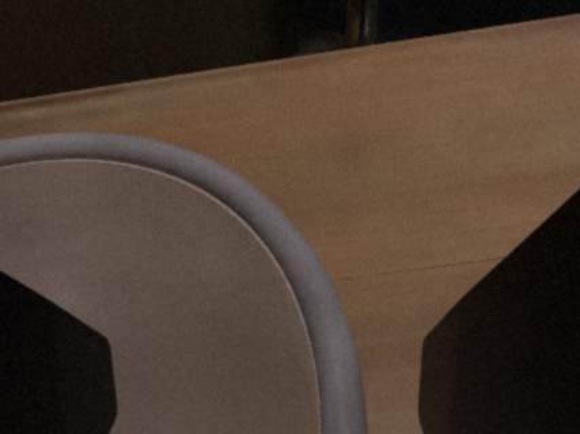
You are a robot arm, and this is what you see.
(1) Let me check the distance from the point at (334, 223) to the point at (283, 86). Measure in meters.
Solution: 0.097 meters
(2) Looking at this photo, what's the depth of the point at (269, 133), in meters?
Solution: 0.267 meters
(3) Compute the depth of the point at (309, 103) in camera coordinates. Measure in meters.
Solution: 0.277 meters
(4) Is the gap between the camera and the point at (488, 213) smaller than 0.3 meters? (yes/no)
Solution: yes
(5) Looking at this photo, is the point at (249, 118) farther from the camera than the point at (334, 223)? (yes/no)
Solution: yes
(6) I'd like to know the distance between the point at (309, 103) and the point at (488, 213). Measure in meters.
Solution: 0.107 meters
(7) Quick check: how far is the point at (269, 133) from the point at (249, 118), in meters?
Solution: 0.016 meters
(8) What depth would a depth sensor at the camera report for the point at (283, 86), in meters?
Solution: 0.289 meters
